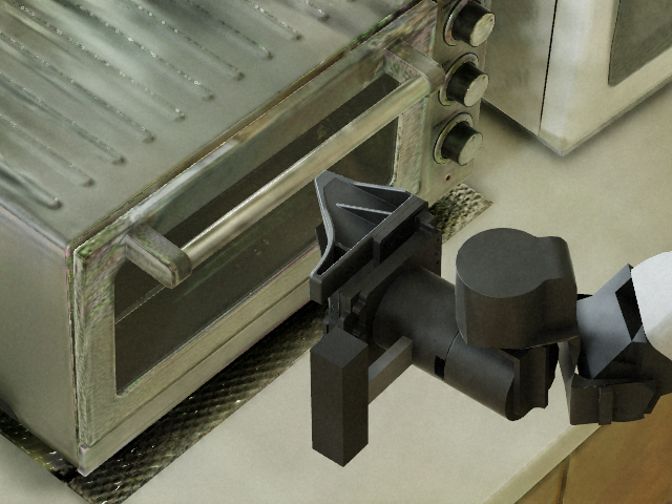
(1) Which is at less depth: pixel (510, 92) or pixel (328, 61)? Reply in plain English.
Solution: The nearer to the camera, of pixel (510, 92) and pixel (328, 61), is pixel (328, 61).
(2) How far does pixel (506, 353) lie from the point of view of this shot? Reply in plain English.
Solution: The camera sees pixel (506, 353) at a depth of 156 centimetres.
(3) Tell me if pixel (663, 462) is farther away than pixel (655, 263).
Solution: Yes
